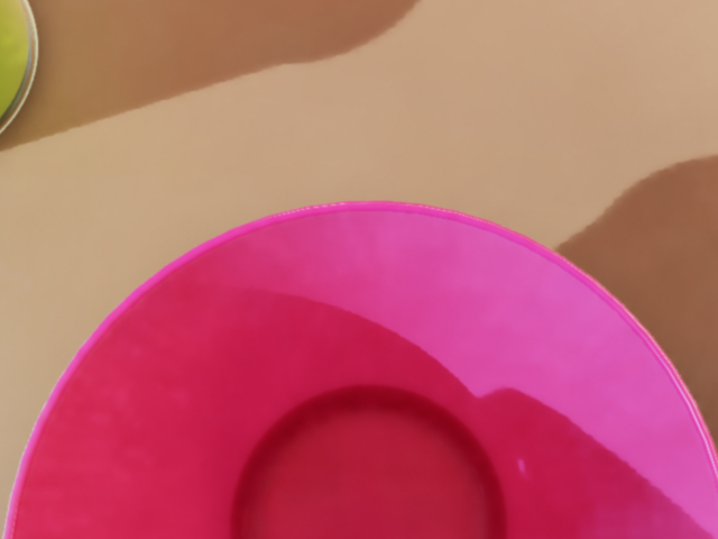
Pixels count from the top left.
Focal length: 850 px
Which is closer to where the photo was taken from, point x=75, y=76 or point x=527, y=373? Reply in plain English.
Point x=527, y=373, by the look of it.
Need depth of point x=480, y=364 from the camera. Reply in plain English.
Approximately 5.3 in.
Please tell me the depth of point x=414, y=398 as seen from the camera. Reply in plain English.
The depth is 6.6 in.
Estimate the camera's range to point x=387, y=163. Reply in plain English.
It's about 7.3 in away.
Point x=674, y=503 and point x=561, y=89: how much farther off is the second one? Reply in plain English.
3.7 in behind.
